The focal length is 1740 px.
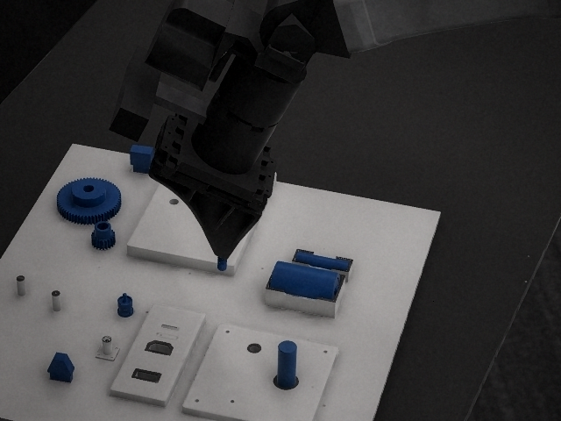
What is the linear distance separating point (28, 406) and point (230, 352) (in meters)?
0.183

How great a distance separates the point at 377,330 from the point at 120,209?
29.6 centimetres

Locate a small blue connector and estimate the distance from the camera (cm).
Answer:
(125, 306), 157.2 cm

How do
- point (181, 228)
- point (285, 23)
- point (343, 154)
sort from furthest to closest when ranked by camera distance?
point (343, 154) → point (181, 228) → point (285, 23)

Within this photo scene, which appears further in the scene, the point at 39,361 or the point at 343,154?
the point at 343,154

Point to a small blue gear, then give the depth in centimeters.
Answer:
[102,239], 164.9 centimeters

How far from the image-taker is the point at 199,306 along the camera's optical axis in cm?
159.4

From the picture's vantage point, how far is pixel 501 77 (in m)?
1.907

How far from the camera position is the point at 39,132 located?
1812mm

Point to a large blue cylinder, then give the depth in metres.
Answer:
(306, 285), 1.578 metres

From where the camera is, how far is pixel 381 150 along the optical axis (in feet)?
5.901

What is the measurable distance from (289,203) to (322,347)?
0.715ft

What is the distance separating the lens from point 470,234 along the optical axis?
5.558 ft

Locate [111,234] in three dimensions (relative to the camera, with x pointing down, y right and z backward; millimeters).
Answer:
(23, -160, -1655)

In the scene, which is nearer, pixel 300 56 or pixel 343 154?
pixel 300 56

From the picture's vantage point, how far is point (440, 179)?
1.762 meters

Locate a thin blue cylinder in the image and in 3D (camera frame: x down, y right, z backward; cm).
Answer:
(322, 264), at (5.0, 3.9, -162.4)

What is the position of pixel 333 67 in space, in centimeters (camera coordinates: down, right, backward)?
(-15.6, 5.8, -191.5)

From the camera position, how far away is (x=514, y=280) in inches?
64.66

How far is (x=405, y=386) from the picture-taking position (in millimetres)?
1528

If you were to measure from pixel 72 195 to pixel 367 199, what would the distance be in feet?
0.950
